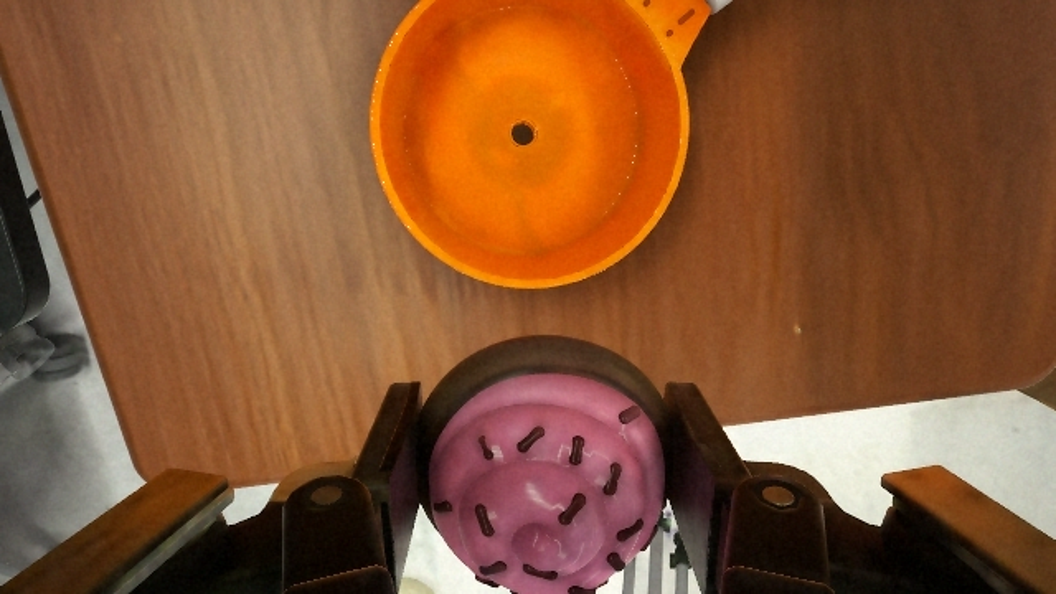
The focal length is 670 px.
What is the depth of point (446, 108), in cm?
20.6
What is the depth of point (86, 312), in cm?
23.0
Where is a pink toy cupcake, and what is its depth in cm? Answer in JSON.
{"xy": [556, 497], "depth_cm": 10.7}
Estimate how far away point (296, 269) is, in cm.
22.8
